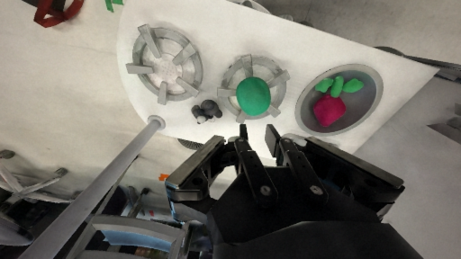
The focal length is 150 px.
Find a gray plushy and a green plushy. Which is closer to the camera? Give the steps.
Gray plushy: pixel (205, 108), depth ≈ 30.0 cm
Green plushy: pixel (251, 99), depth ≈ 23.7 cm
Compare the depths: 23.7 < 30.0
Answer: green plushy
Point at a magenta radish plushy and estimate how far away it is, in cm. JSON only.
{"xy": [326, 117], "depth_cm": 33.1}
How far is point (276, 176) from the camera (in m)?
0.091
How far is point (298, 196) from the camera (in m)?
0.077
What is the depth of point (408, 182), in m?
0.268
